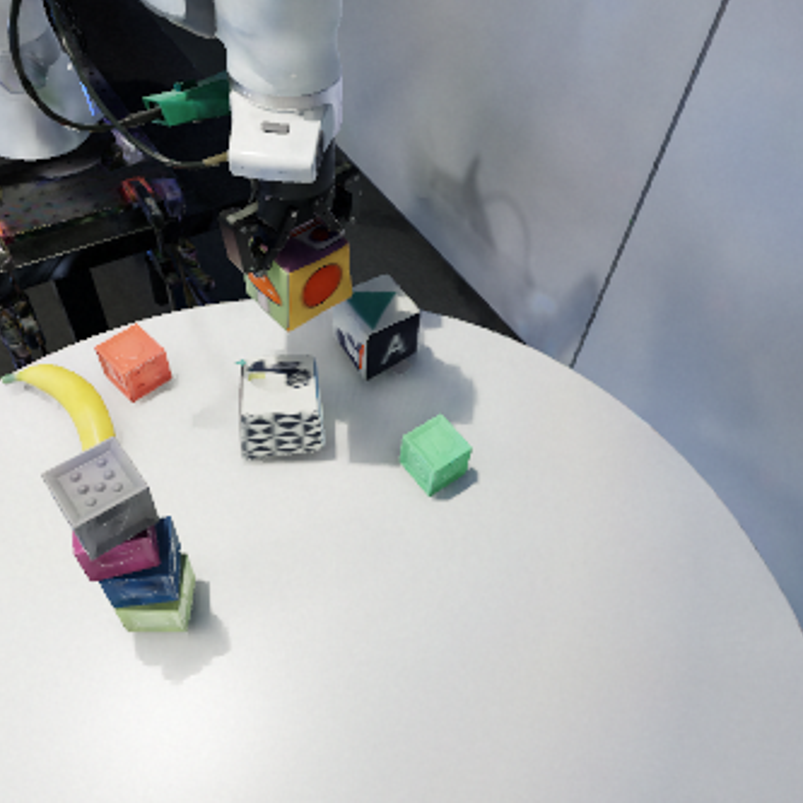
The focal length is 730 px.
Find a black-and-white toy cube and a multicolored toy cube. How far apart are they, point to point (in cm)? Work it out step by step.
Black-and-white toy cube: pixel (278, 399), depth ≈ 74.3 cm
Multicolored toy cube: pixel (305, 268), depth ≈ 67.8 cm
Gap in the image plane ≈ 13.0 cm
Depth gap = 74.3 - 67.8 = 6.5 cm
Straight-line distance = √(gap in the image plane² + depth gap²) = √(13.0² + 6.5²) = 14.5 cm
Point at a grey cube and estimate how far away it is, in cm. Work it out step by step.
Location: (90, 481)
Opposite edges: (78, 453), (128, 539)
Span in the image = √((128 - 78)² + (539 - 453)²) = 99 px
Actual span ≈ 7.5 cm
Distance from the camera = focal length · actual span / span in the image = 730 · 7.5 / 99 = 55.3 cm
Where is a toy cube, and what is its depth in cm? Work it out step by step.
Location: (370, 341)
Opposite edges: (347, 351), (414, 305)
Span in the image = √((414 - 347)² + (351 - 305)²) = 81 px
Actual span ≈ 9.9 cm
Distance from the camera = focal length · actual span / span in the image = 730 · 9.9 / 81 = 89.2 cm
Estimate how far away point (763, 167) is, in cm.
117.5
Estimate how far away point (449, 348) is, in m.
0.92
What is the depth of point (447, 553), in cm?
74.8
